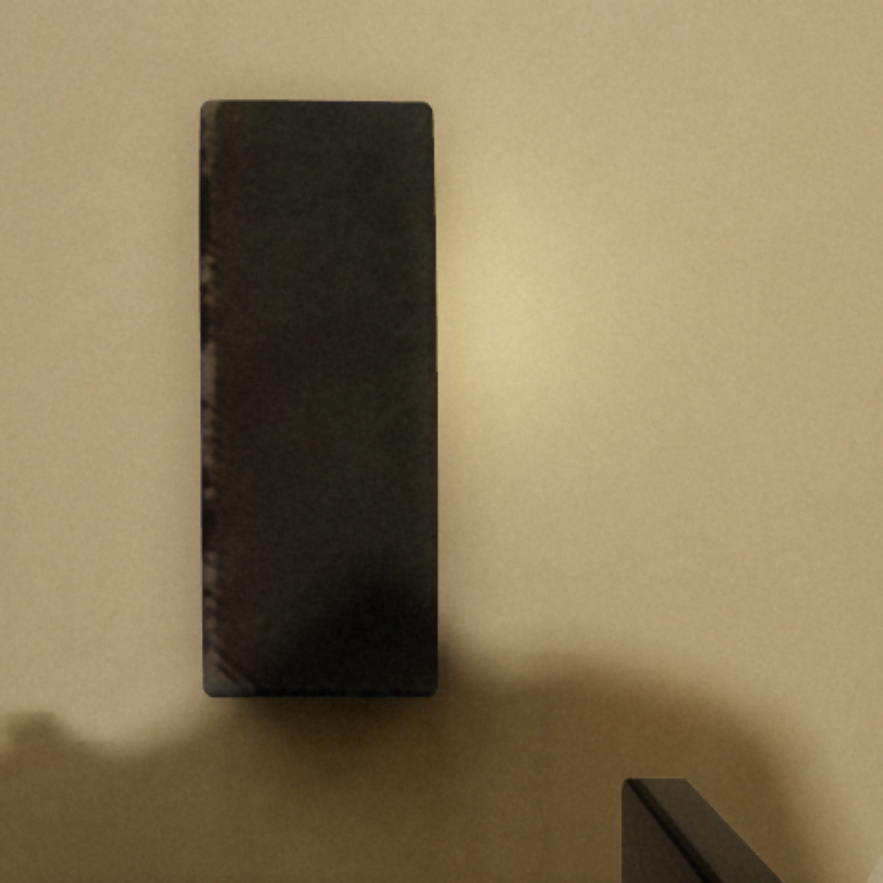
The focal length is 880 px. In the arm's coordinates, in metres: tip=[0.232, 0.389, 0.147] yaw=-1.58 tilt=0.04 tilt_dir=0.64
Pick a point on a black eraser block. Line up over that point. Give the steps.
Black eraser block: pixel (354, 271)
Spot straight below the gripper: (295, 679)
Offset right in the picture ≈ 0.012 m
Offset up in the picture ≈ 0.084 m
Picture right, in the arm's axes = (cos(yaw), sin(yaw)) = (cos(-1.58), sin(-1.58)) = (-0.009, -1.000)
Picture up, in the arm's axes = (-sin(yaw), cos(yaw)) = (1.000, -0.009)
Move = offset right · picture right + offset up · picture up = 0.012 · (-0.009, -1.000) + 0.084 · (1.000, -0.009) = (0.084, -0.013) m
Target = tip + move = (0.232, 0.389) + (0.084, -0.013) = (0.316, 0.376) m
Distance to move = √(0.084² + (-0.013)²) = 0.085 m
Already lined up (within 0.02 m)? 0.085 ≥ 0.02, so no
